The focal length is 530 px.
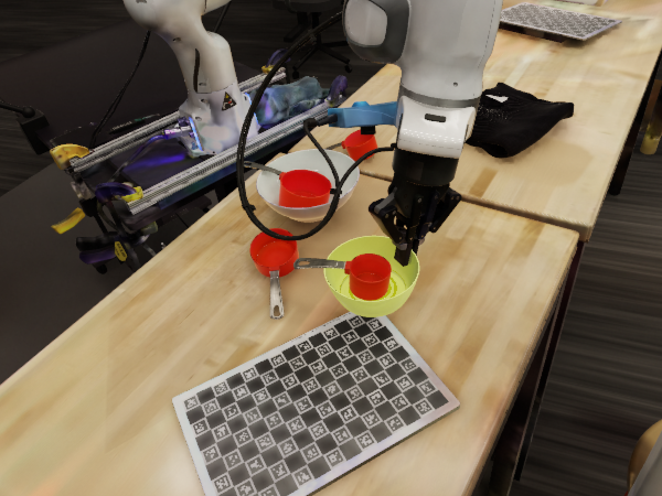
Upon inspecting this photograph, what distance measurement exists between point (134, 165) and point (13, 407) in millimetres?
643

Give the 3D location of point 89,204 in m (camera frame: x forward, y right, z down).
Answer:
(1.261, -0.568, -0.103)

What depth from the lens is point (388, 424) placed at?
0.617 metres

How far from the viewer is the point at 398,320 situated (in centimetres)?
74.1

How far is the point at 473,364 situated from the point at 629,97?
79.4 cm

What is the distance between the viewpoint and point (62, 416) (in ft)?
2.241

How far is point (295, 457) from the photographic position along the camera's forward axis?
23.60 inches

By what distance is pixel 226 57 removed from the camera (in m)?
1.094

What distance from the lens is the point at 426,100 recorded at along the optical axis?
0.536 m

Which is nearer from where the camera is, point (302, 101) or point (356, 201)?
point (356, 201)

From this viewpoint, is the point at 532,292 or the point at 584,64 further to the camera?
the point at 584,64

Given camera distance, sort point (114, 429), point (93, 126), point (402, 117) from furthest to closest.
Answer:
1. point (93, 126)
2. point (114, 429)
3. point (402, 117)

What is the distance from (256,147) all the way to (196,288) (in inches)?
18.59

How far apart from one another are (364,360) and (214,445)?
0.208 m

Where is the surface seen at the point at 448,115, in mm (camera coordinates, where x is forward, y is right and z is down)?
(531, 118, -133)

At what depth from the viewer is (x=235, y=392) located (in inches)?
26.50

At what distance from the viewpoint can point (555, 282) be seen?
0.761m
